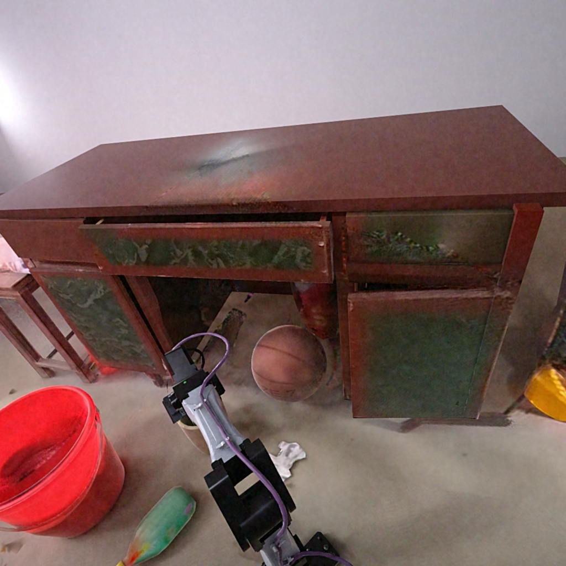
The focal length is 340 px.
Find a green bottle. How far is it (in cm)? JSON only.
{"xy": [167, 527], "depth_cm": 80.1}
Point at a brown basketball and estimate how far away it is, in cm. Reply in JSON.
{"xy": [292, 378], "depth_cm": 95.5}
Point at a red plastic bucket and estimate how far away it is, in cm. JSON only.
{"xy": [68, 499], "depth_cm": 77.4}
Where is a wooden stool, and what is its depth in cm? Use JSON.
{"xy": [27, 283], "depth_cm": 103.7}
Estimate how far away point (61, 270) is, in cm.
86.8
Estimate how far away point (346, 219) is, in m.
0.564
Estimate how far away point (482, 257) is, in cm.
54.4
